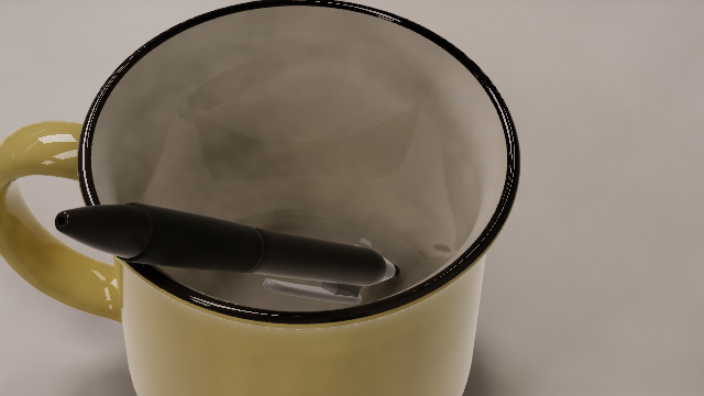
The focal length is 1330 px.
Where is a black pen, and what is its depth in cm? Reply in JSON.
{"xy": [154, 229], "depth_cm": 25.7}
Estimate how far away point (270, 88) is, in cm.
33.3
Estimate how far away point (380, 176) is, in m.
0.352
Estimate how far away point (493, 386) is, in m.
0.353
